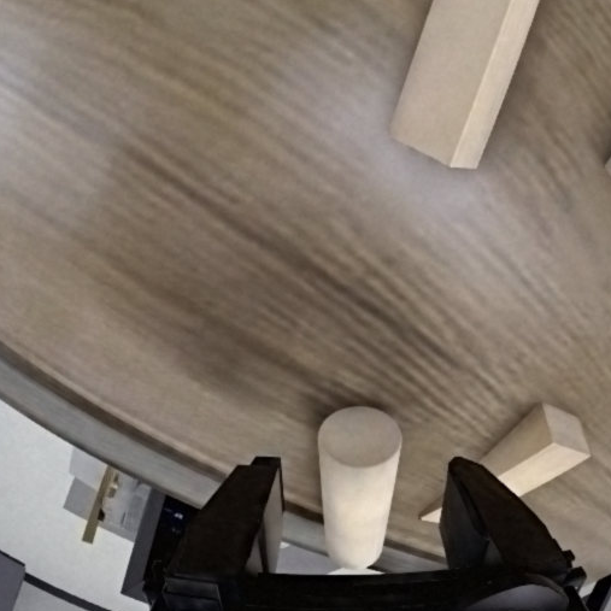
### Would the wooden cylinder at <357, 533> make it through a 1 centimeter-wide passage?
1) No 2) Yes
1) No

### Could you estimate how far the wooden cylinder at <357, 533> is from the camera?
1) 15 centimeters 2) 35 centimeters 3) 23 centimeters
1) 15 centimeters

